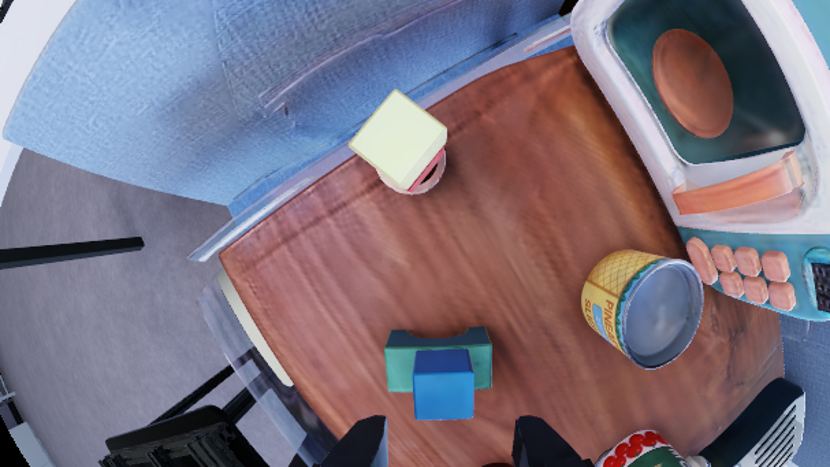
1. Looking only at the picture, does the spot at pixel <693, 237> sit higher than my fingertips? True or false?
True.
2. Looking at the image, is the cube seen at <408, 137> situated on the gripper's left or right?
Relative to my fingers, the cube seen at <408, 137> is on my left.
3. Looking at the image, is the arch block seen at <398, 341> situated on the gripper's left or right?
Relative to my fingers, the arch block seen at <398, 341> is on my left.
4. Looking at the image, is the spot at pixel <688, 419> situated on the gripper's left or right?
Relative to my fingers, the spot at pixel <688, 419> is on my right.
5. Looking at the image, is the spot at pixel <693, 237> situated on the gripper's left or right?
Relative to my fingers, the spot at pixel <693, 237> is on my right.
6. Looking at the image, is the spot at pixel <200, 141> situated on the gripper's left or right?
Relative to my fingers, the spot at pixel <200, 141> is on my left.
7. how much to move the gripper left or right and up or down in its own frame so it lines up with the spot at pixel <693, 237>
The alignment correction needed for the spot at pixel <693, 237> in the tool frame is 168 millimeters to the right and 73 millimeters up.
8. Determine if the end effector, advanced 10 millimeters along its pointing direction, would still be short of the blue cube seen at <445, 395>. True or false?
True.
